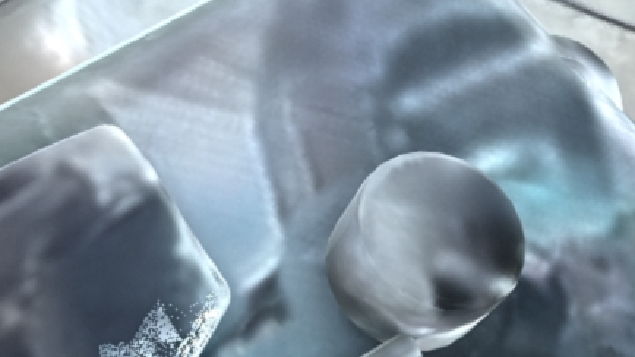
Measured from the camera, the round steel blank at pixel column 458, row 236 is 15.1 centimeters away.
Along the camera's viewing axis, the surface at column 198, row 347 is 14.9 centimeters out.
Looking through the camera, the surface at column 454, row 294 is about 14.6 centimeters away.
Straight-line distance, the round steel blank at pixel column 458, row 236 to the surface at column 448, row 204: 0.5 centimeters.
The surface at column 110, row 337 sits 14.5 centimeters from the camera.
